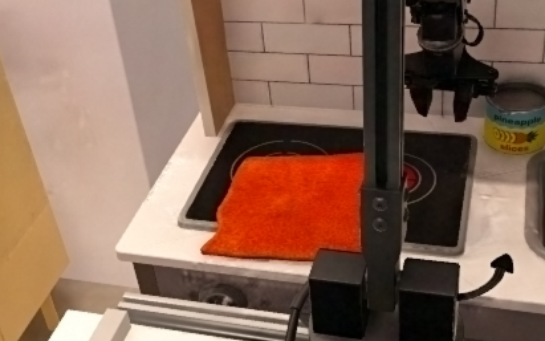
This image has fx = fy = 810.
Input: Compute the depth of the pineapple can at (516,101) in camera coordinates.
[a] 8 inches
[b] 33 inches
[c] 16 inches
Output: [b] 33 inches
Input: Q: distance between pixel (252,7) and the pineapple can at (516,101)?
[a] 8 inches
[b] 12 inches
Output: [b] 12 inches
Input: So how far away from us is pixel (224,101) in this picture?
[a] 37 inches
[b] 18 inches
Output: [a] 37 inches
